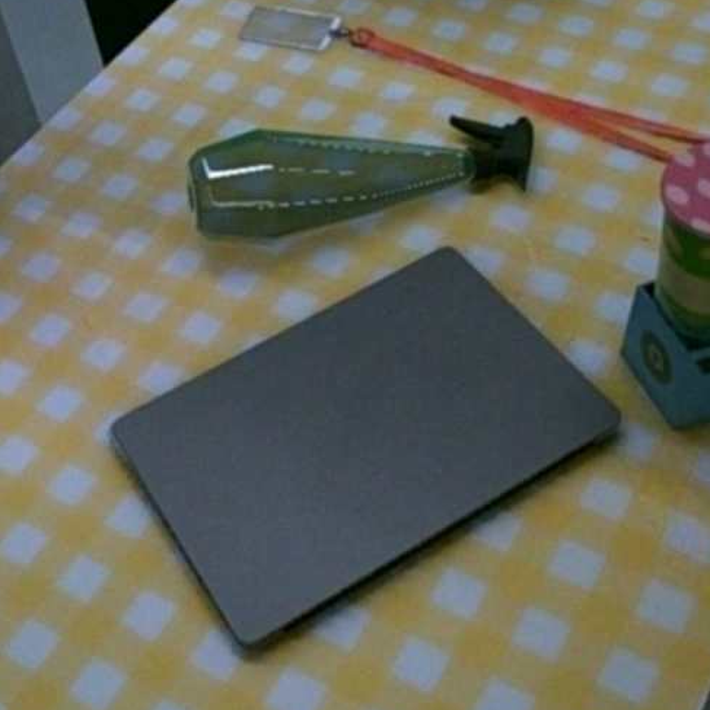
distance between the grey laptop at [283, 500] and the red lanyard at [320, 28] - 55.9 cm
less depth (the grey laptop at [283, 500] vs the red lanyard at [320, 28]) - the grey laptop
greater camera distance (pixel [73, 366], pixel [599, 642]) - pixel [73, 366]
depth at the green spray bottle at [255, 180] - 89.7 cm
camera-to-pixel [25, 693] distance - 74.0 cm
